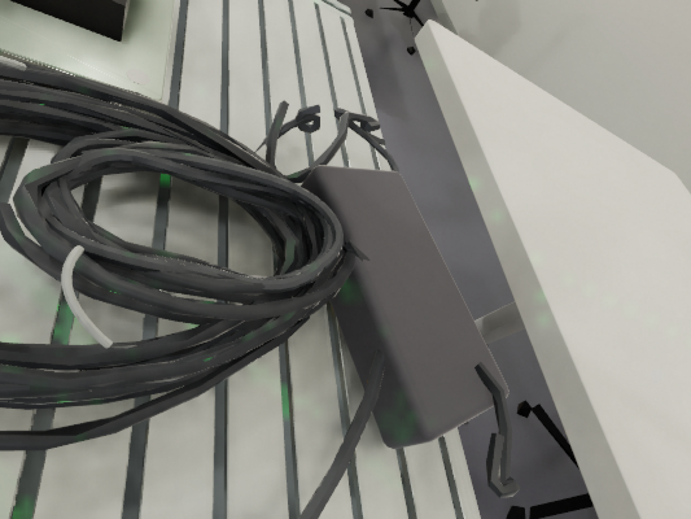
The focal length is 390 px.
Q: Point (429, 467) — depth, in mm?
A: about 199 mm
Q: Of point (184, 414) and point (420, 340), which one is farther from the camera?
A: point (420, 340)
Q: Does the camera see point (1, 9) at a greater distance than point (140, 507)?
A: yep
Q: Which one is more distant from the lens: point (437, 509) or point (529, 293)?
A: point (529, 293)
